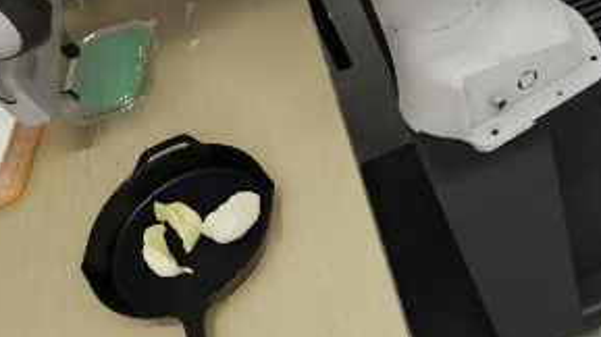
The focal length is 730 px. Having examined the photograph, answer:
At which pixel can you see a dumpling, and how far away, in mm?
[221,225], 790 mm

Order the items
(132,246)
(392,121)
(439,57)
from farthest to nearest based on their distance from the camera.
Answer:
1. (392,121)
2. (132,246)
3. (439,57)

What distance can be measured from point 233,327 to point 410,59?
0.317 m

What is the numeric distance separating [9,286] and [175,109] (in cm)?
28.1

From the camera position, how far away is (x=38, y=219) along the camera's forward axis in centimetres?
94.3

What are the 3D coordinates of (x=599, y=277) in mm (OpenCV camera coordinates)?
(532, 193, 1224)

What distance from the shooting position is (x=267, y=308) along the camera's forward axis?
73.9 centimetres

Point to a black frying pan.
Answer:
(190, 184)

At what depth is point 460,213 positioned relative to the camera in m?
0.840

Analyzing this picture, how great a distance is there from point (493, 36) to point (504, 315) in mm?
536

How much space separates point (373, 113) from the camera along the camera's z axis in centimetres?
185.3

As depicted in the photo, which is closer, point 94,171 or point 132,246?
point 132,246

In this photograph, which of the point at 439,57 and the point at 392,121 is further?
the point at 392,121

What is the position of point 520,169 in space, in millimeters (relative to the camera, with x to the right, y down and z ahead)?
(249, 0, 800)

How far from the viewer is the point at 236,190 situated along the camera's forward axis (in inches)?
33.13

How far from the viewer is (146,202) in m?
0.883

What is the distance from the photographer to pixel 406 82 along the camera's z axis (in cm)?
73.2

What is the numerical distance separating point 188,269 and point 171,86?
294mm

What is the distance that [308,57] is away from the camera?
0.931m
